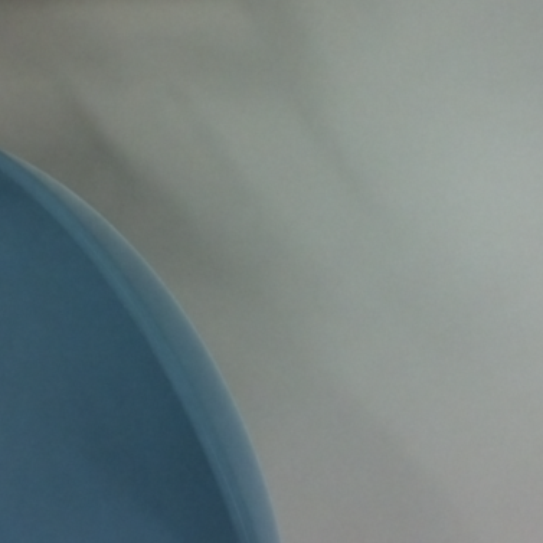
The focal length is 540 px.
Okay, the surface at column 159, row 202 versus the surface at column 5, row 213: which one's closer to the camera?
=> The surface at column 5, row 213
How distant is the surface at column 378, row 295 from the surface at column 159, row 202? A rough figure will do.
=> 13 cm
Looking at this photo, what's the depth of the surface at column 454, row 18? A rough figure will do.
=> 26 cm
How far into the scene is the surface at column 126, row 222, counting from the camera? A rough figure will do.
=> 30 cm
